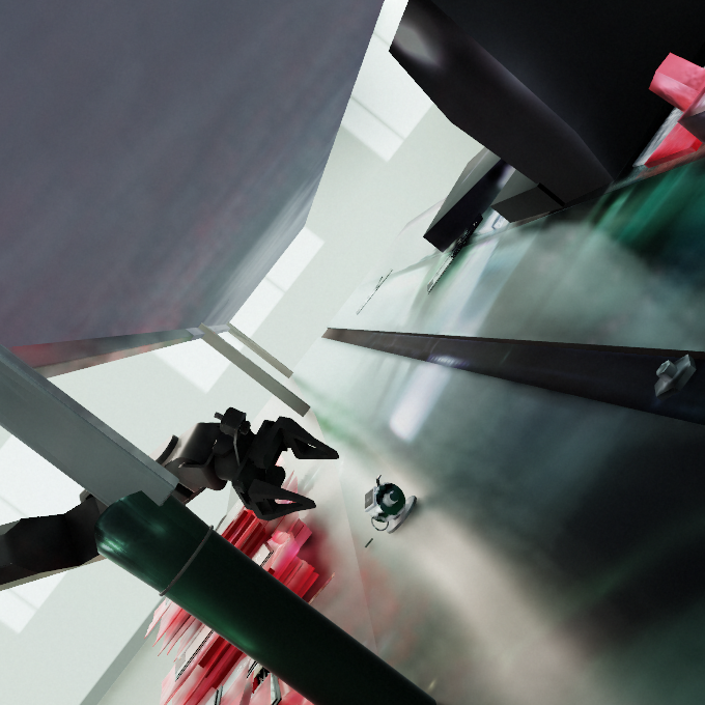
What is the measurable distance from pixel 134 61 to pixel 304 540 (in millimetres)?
1172

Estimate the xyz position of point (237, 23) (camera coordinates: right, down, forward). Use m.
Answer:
(-0.089, -0.255, 0.783)

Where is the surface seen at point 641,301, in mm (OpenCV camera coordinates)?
(286, -51, 1007)

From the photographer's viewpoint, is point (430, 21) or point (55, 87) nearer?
point (55, 87)

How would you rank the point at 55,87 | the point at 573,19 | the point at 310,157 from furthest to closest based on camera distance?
the point at 310,157 > the point at 573,19 > the point at 55,87

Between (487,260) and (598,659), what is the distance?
1485 mm

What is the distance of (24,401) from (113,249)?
0.29 metres

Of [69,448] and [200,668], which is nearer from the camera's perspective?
[69,448]

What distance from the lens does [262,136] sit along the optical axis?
1.37 m

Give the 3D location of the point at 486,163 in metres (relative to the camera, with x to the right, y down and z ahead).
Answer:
(0.360, -0.507, 2.718)

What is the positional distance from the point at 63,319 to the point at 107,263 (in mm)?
70

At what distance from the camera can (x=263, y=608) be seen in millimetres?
726

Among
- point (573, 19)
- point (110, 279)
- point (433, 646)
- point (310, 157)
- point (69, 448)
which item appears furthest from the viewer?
point (310, 157)

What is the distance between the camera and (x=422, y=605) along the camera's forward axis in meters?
0.95

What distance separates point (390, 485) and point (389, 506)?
0.03 m

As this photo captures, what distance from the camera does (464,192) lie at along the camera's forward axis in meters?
2.68

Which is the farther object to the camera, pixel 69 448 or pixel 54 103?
pixel 69 448

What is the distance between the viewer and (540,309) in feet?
4.45

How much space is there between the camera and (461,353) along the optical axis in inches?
66.53

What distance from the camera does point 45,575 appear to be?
149.1 centimetres

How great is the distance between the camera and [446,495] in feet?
3.73

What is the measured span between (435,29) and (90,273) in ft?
2.44

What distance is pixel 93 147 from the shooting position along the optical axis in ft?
2.17
